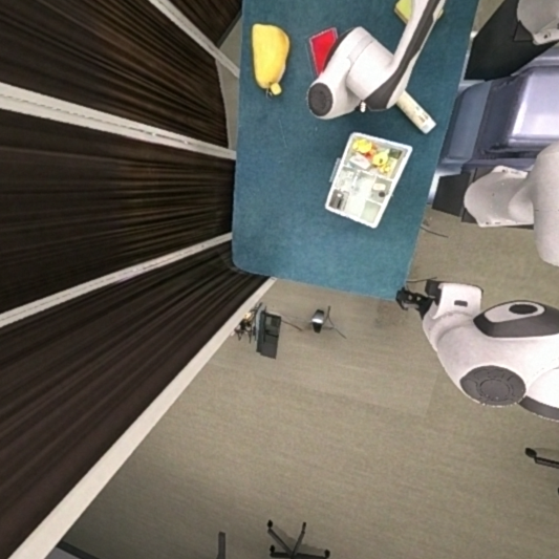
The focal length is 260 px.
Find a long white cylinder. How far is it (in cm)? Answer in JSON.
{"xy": [410, 111], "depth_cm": 80.1}
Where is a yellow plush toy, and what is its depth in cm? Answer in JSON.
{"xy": [271, 59], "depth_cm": 82.1}
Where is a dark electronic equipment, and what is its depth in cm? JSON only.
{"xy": [267, 345], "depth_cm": 208.1}
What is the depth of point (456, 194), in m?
0.92
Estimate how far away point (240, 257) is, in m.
1.12
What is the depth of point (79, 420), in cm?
44.2
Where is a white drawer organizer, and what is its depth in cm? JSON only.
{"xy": [357, 209], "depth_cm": 77.2}
